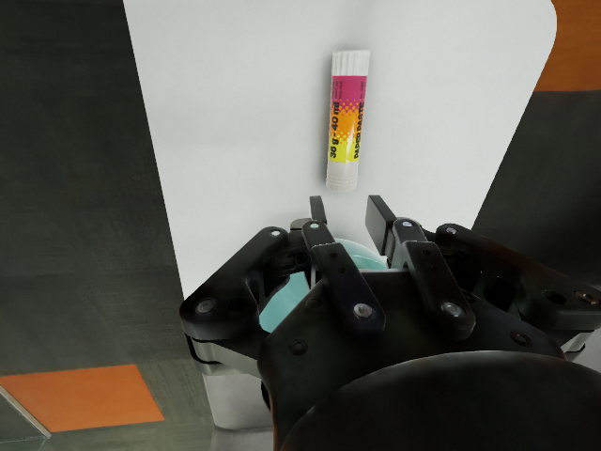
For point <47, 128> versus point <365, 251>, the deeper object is point <47, 128>.
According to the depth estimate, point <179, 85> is 0.22m from the camera.
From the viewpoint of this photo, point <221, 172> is 0.26m away.
